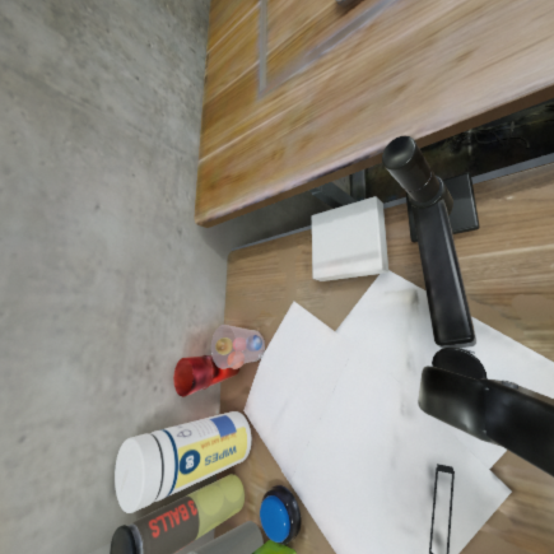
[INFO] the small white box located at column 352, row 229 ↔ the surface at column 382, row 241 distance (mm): 60
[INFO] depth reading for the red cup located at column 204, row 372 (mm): 605
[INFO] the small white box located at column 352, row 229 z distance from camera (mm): 499
